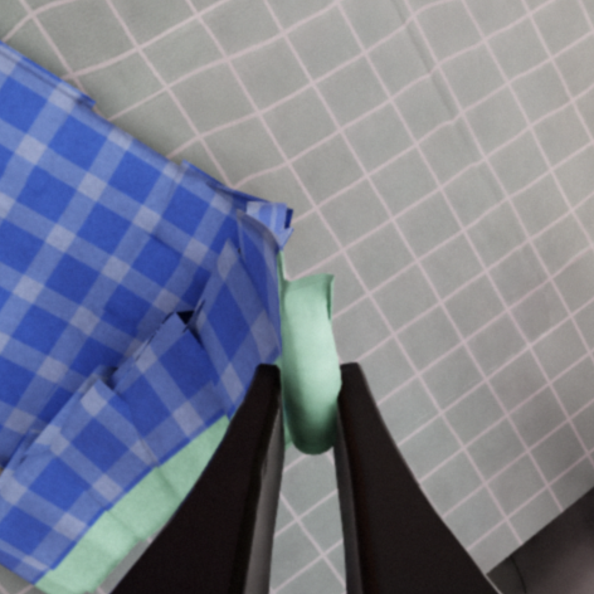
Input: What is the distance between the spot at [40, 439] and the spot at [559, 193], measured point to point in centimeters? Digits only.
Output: 41.2
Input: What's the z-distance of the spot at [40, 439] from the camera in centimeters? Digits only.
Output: 24.3
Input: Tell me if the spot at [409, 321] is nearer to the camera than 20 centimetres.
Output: No.
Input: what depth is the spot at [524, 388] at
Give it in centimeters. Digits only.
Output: 35.4
